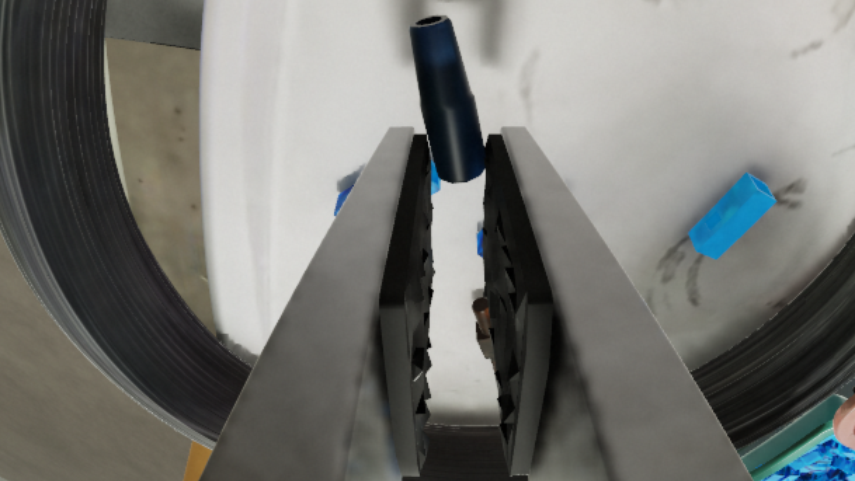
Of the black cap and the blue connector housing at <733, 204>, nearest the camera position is the black cap.
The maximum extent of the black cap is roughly 25 mm.
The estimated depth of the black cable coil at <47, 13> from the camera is 58 mm.
